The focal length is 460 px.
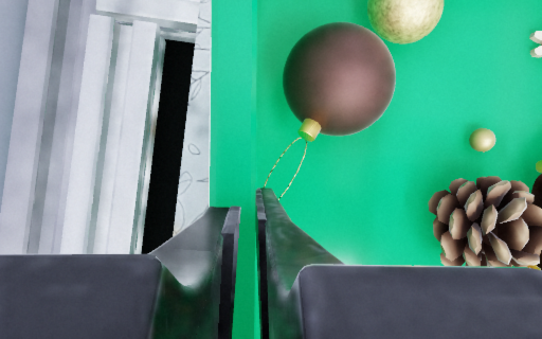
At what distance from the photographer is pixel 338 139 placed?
0.603 ft

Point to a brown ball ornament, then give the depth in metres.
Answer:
(326, 69), 0.145 metres

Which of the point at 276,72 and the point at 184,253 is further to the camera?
the point at 276,72

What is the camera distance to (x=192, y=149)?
0.607ft

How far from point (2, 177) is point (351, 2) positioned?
18.4 cm

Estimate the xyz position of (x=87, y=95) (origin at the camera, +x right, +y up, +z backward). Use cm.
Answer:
(-8.0, 3.2, -20.0)

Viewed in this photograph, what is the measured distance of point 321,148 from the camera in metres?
0.183

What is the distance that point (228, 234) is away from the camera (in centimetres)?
9.8

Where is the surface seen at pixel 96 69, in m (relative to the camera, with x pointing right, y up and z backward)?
(-0.077, 0.044, -0.201)

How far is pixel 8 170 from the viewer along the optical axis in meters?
0.217

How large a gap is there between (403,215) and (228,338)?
108mm

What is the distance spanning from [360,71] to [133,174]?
0.110 metres

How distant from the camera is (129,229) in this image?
7.89 inches

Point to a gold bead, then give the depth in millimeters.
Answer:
(479, 141), 183 millimeters

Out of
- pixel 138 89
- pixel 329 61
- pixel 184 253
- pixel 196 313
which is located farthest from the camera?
pixel 138 89

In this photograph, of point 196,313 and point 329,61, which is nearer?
point 196,313

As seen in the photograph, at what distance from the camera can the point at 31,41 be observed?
0.220 metres

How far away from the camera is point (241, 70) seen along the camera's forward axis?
0.119m

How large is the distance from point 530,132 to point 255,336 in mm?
142
